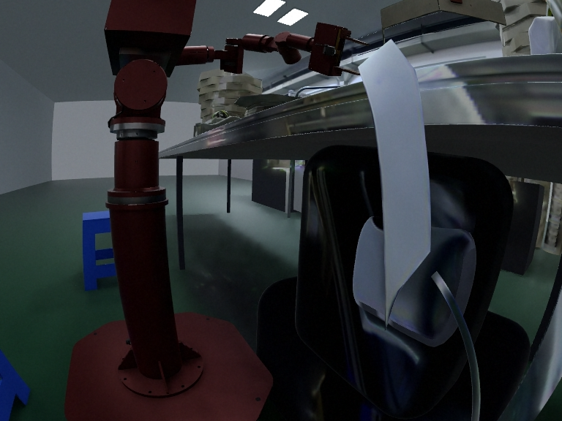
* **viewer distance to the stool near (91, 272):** 139 cm
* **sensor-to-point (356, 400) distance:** 40 cm
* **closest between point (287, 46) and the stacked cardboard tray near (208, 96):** Point (287, 46)
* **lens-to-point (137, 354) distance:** 55 cm
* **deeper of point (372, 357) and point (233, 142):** Point (233, 142)
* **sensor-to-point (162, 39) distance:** 41 cm
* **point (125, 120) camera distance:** 45 cm
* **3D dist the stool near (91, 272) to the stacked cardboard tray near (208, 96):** 133 cm
